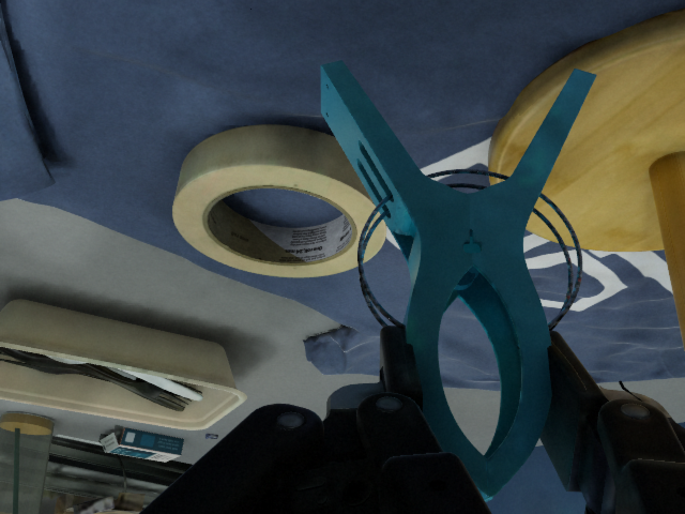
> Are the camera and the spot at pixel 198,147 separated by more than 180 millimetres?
yep
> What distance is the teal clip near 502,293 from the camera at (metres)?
Roughly 0.160 metres from the viewpoint.
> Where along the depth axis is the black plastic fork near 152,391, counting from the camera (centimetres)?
It's about 61.7 centimetres away.
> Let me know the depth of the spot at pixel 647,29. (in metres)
That's 0.245 metres.
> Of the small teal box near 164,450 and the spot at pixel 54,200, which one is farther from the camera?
The small teal box near 164,450 is deeper.
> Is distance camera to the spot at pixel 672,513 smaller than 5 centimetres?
nope
